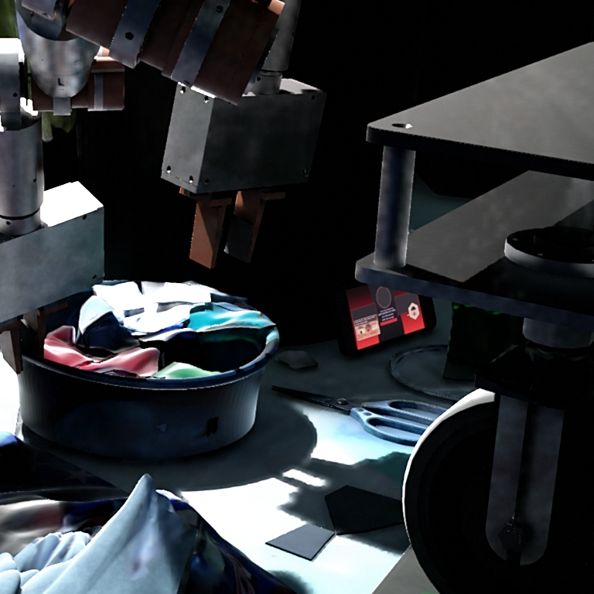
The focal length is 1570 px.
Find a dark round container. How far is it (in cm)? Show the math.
Location: (109, 427)
Opposite edges: (20, 409), (259, 389)
Apparent span = √((259 − 20)² + (409 − 389)²) = 240 px
Physical span ≈ 21.7 cm
Distance = focal length × physical span ÷ apparent span = 1570 × 21.7 ÷ 240 = 142.0 cm
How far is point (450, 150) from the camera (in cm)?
95.0
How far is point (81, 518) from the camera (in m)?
1.216
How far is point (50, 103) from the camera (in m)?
1.202
